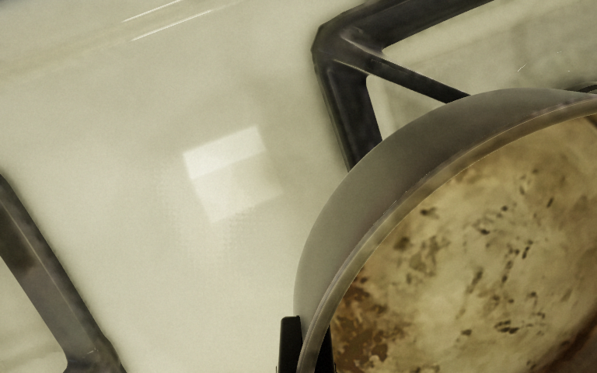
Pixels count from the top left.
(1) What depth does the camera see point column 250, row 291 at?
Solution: 271 mm
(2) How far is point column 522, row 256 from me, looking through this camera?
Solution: 206 mm
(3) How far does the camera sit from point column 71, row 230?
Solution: 241 mm
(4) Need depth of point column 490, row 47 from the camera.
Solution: 279 mm
